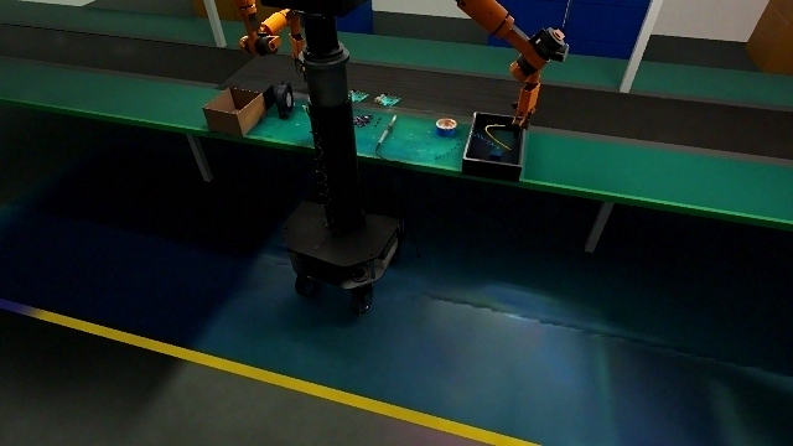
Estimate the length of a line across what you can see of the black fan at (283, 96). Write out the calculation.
Physical size ≈ 17.3 cm
Edges: (281, 81), (288, 118)
Apparent size = √((288 − 281)² + (118 − 81)²) = 38 px
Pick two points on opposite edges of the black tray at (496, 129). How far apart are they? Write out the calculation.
Physical size ≈ 23.0 cm
Edges: (466, 142), (523, 150)
Apparent size = √((523 − 466)² + (150 − 142)²) = 58 px
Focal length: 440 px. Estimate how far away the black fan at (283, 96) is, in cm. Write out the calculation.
Depth = focal length × physical size ÷ apparent size = 440 × 17.3 ÷ 38 = 200.3 cm
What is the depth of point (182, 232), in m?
2.47
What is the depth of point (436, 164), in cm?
179.4
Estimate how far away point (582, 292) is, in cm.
213.3
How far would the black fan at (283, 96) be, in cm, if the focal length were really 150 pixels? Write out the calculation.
Depth = focal length × physical size ÷ apparent size = 150 × 17.3 ÷ 38 = 68.3 cm
